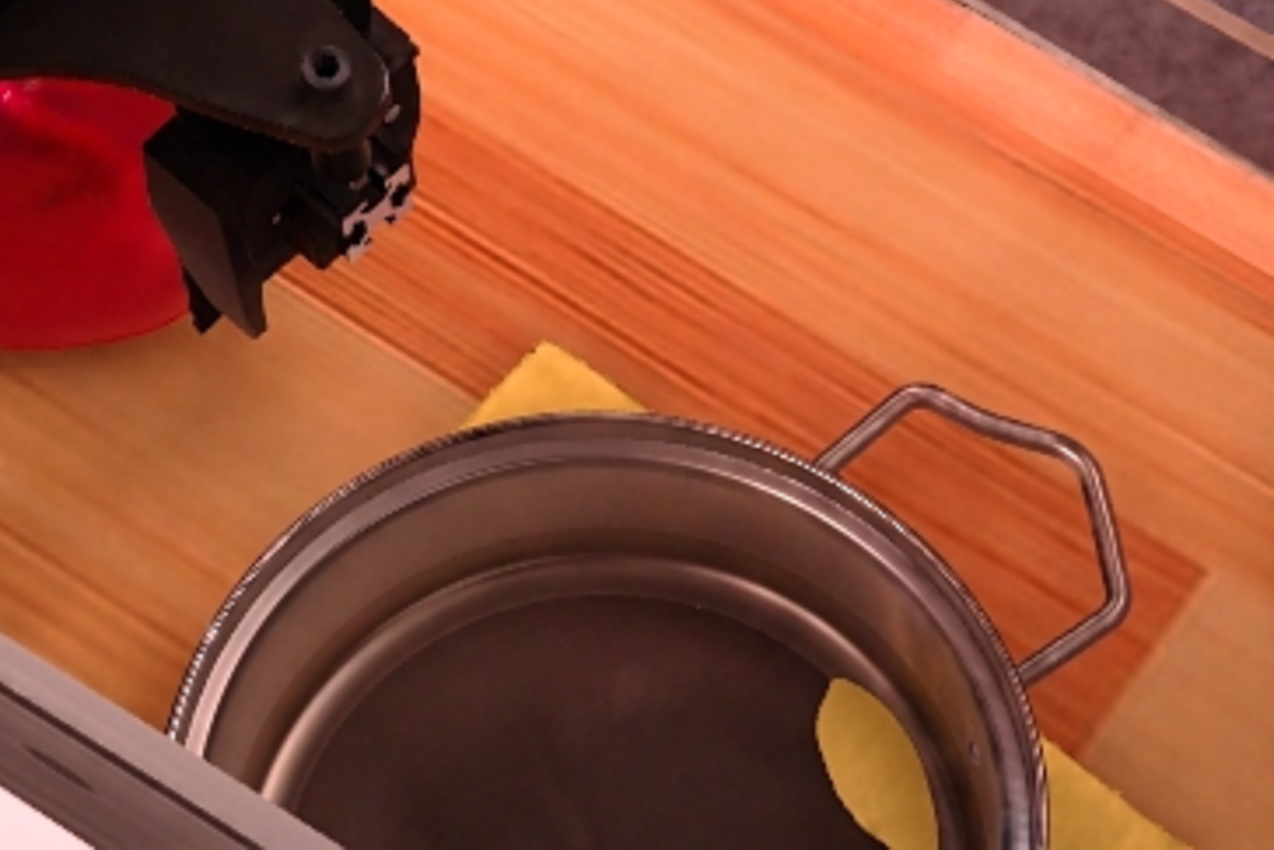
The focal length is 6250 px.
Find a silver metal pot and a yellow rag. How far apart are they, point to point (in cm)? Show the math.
Silver metal pot: at (484, 585), depth: about 75.3 cm
Yellow rag: at (887, 802), depth: about 73.6 cm
Gap in the image plane: about 5.3 cm
Depth gap = 75.3 - 73.6 = 1.7 cm
Total distance = sqrt(gap in the image plane^2 + depth gap^2) = sqrt(5.3^2 + 1.7^2) = 5.6 cm
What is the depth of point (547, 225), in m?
0.79
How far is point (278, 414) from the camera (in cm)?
77.6
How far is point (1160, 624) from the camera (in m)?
0.75
